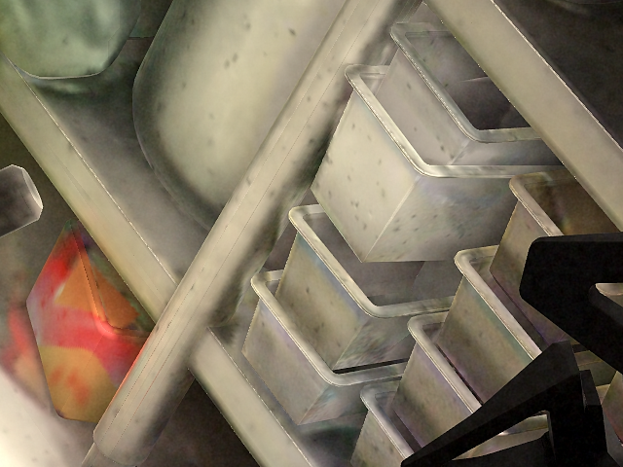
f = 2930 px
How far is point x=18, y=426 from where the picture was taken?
approx. 2.18 m
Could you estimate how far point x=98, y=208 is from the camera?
approx. 2.14 m
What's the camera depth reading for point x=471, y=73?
approx. 1.98 m
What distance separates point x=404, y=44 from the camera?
approx. 1.89 m
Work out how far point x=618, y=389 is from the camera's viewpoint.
approx. 1.83 m
